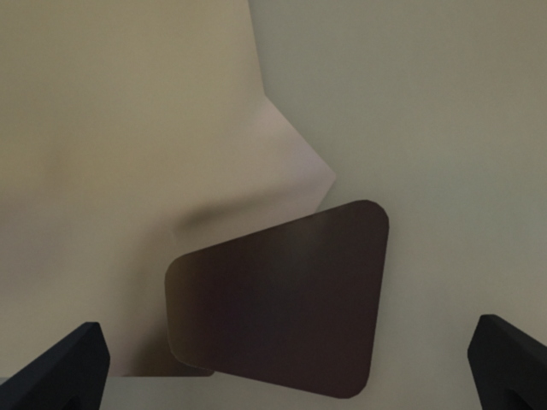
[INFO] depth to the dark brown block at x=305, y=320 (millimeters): 119
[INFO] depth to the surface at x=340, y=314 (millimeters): 120
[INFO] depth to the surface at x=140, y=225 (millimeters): 134
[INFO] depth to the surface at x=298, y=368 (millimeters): 115
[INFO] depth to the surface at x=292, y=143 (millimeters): 143
